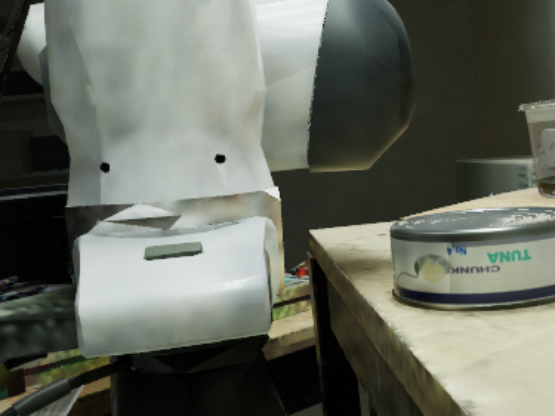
### Estimate depth: the tuna can located at (432, 249). Report lengths in mm. Number only.
313

### Quick one: the surface at (45, 273) or the surface at (366, 111), which is farther out from the camera?
surface at (45, 273)

### In the actual world, the tuna can located at (432, 249) is how far from the surface at (315, 239) (mm)? Number only.
280

### Who's closer to the camera, the surface at (315, 239) or the surface at (385, 9)?
surface at (385, 9)

### What is the distance between the camera and the surface at (302, 276) (mm)? Number only.
1180

### distance from camera to the surface at (271, 88) (mm)? Number only.
377

### depth of the surface at (379, 88)
Report lengths in mm. Number only.
379

### What distance separates the surface at (302, 276) from the surface at (385, 9) (mm)? Number only.
812

